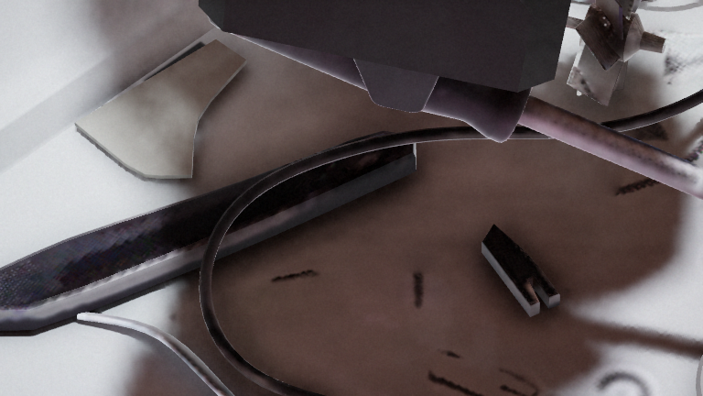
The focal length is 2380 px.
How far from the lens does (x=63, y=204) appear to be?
61.5 cm

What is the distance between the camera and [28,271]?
587 millimetres

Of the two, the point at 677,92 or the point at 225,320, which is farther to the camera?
the point at 677,92

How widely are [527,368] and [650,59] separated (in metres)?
0.11

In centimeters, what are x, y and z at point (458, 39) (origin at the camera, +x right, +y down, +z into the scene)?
(1.8, -2.6, 39.1)

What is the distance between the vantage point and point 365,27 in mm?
393

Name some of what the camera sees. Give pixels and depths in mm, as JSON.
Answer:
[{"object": "black cord", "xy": [297, 166], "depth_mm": 590}, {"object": "flat angular plate", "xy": [176, 96], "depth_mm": 635}, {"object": "long curved white strip", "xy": [193, 364], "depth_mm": 570}, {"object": "small black clip", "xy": [524, 274], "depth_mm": 586}]

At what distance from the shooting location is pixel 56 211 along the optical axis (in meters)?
0.61

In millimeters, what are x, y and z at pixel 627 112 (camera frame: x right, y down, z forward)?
(73, -23, 629)

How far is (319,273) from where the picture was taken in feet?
1.96

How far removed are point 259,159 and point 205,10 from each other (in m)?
0.22

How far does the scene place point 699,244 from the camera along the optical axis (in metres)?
0.60

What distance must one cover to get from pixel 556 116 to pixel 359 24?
0.13 meters

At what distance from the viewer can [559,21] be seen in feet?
1.28

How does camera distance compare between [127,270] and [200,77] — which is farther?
[200,77]

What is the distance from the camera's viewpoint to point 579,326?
58.2cm

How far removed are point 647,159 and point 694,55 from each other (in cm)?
13.5
